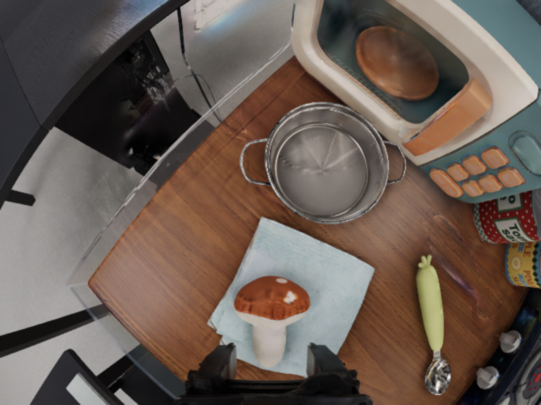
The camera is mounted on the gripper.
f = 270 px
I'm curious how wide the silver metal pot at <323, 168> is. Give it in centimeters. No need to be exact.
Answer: about 10 cm
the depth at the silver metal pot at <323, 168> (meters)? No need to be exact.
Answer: about 0.23 m
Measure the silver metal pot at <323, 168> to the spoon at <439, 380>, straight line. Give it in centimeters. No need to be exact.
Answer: about 25 cm
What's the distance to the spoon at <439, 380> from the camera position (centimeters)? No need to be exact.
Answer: about 19 cm
